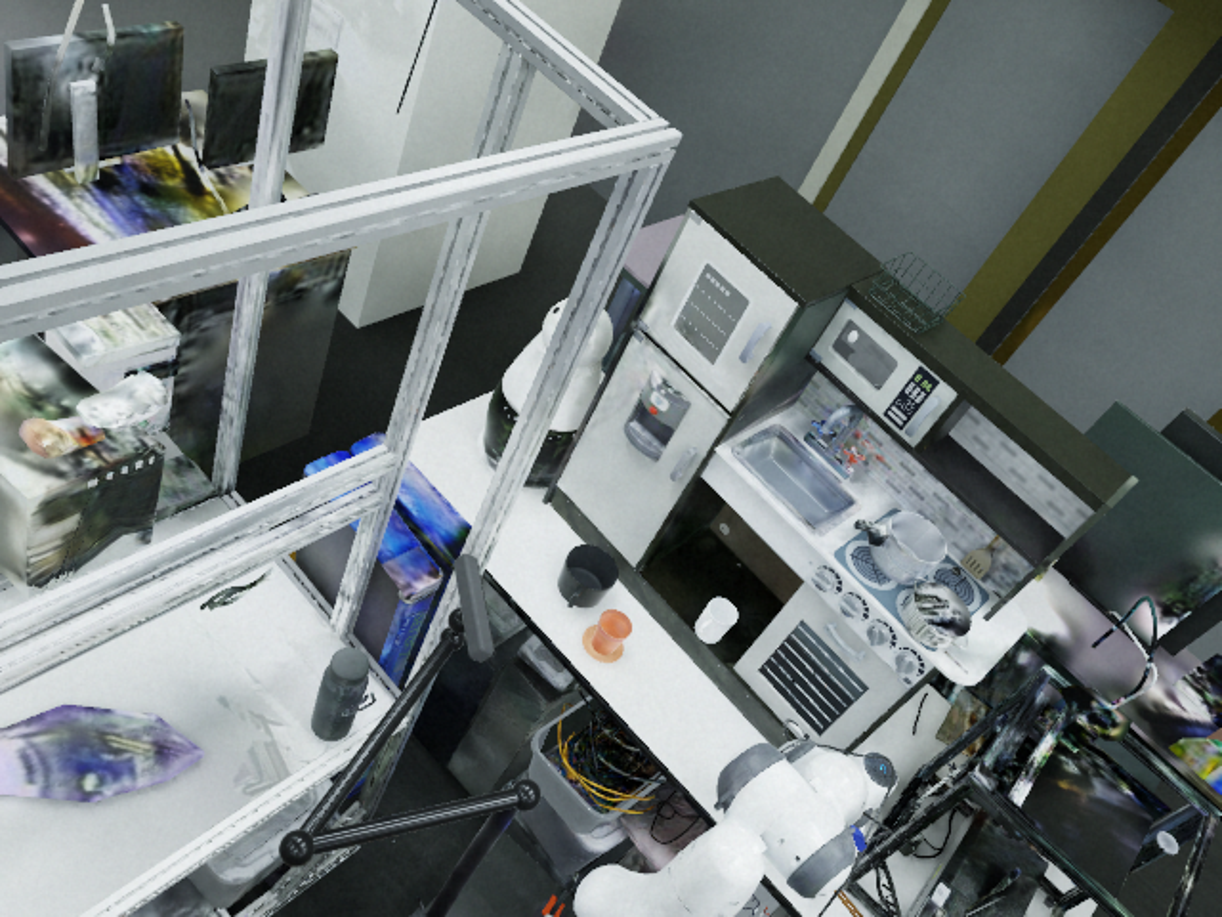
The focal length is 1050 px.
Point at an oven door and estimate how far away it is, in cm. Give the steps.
Pixel: (816, 661)
Opposite edges: (767, 624), (868, 725)
Apparent size = sqrt((868 - 767)**2 + (725 - 624)**2) = 143 px
Real size ~ 28.2 cm
Distance from the camera = focal length * real size / apparent size = 1050 * 28.2 / 143 = 207.1 cm
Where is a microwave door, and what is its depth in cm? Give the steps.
Pixel: (850, 329)
Opposite edges: (827, 327), (935, 420)
Apparent size = sqrt((935 - 827)**2 + (420 - 327)**2) = 143 px
Real size ~ 27.3 cm
Distance from the camera = focal length * real size / apparent size = 1050 * 27.3 / 143 = 200.5 cm
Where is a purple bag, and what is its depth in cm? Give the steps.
Pixel: (44, 767)
Opposite edges: (102, 709), (102, 798)
Apparent size = 798 - 709 = 89 px
Real size ~ 17.1 cm
Distance from the camera = focal length * real size / apparent size = 1050 * 17.1 / 89 = 201.7 cm
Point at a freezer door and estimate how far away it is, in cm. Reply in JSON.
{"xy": [697, 283], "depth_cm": 201.1}
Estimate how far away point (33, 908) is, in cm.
173.0
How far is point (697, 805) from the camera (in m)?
2.167
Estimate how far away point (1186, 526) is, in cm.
210.3
